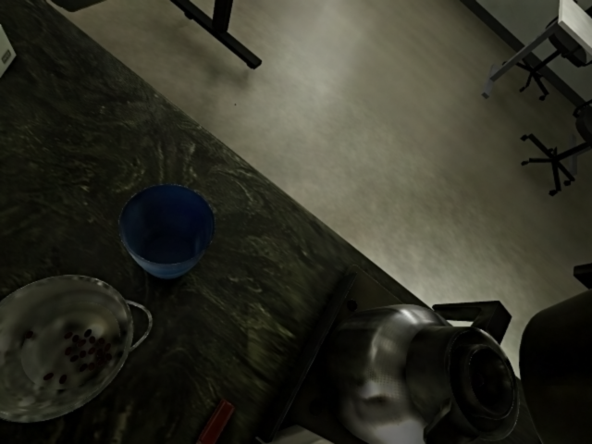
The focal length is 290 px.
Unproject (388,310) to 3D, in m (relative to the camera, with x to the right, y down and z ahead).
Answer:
(0.111, 0.107, 0.352)

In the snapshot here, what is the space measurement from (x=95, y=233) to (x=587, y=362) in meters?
0.46

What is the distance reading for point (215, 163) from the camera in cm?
45.9

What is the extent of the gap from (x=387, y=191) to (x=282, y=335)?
1.59m

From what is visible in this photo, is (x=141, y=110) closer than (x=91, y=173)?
No

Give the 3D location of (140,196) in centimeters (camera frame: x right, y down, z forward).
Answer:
(-15.2, -2.5, 28.4)

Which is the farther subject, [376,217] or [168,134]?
[376,217]

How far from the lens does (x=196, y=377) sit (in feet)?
1.12

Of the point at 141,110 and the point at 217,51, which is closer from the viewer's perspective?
the point at 141,110

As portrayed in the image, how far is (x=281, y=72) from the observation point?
187.9cm

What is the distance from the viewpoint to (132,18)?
158.9 cm

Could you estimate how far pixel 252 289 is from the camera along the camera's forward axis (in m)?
0.41

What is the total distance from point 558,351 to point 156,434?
36.5 centimetres

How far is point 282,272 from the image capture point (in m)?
0.43

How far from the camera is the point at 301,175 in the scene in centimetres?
162.1

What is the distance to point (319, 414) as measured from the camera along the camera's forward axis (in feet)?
1.19

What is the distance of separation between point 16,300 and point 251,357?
9.76 inches
